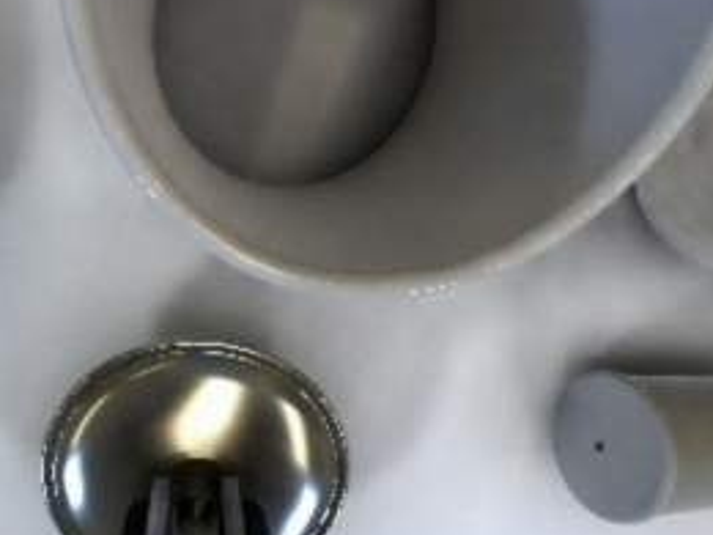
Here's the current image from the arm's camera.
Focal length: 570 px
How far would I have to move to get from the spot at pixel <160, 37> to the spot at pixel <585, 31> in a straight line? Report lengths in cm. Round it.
Going straight from the spot at pixel <160, 37> to the spot at pixel <585, 31> covers 10 cm.
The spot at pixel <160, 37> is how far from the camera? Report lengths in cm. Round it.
The spot at pixel <160, 37> is at a depth of 15 cm.
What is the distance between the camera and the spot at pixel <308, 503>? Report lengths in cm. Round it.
The distance from the camera to the spot at pixel <308, 503> is 17 cm.
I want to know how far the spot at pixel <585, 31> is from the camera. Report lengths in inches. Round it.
The range from the camera to the spot at pixel <585, 31> is 4 in.
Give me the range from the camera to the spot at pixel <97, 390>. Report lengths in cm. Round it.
The spot at pixel <97, 390> is at a depth of 15 cm.
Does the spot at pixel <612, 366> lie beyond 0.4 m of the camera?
Nope.
